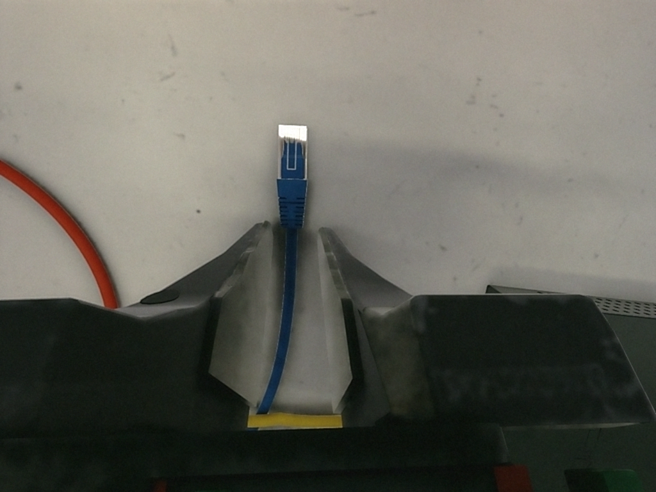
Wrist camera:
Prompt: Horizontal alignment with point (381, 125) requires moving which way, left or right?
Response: right

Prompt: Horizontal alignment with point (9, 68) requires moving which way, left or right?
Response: left

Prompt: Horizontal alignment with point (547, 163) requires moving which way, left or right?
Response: right

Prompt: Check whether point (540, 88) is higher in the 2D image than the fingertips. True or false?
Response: true

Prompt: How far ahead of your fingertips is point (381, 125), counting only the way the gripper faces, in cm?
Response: 4.2 centimeters

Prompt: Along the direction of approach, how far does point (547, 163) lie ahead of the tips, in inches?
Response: 1.2 inches

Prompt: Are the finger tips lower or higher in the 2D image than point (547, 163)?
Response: lower

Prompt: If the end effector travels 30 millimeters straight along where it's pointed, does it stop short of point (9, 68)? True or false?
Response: true

